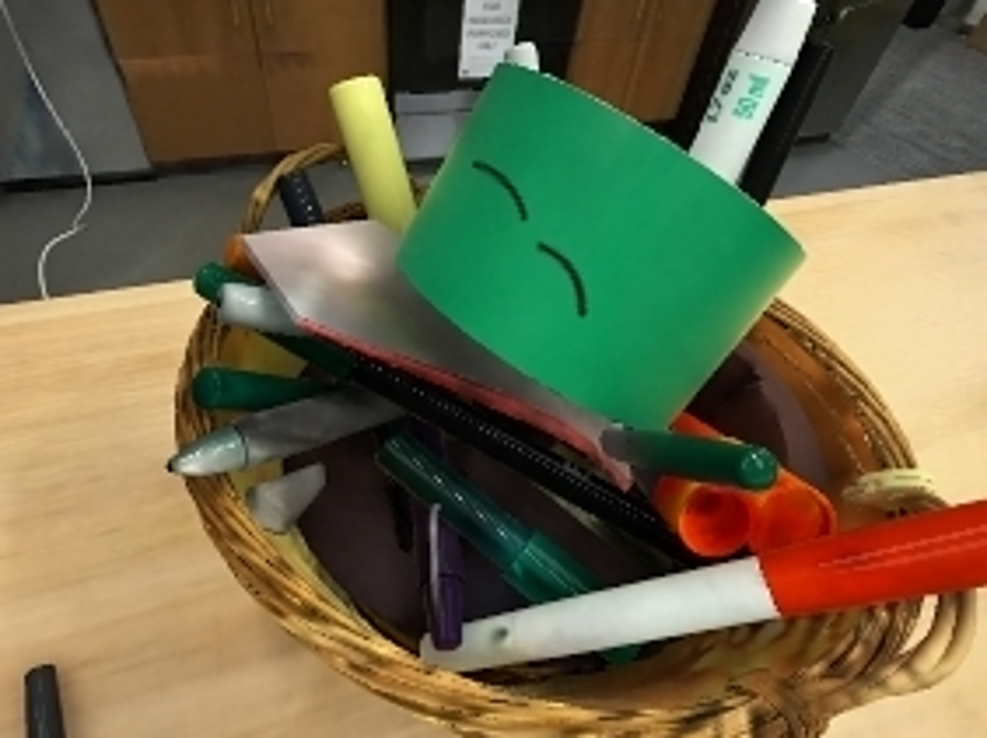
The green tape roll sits 4 inches from the camera.
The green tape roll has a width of 2 inches.
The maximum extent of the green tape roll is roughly 3 inches.
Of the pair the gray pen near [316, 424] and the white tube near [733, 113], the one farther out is the white tube.
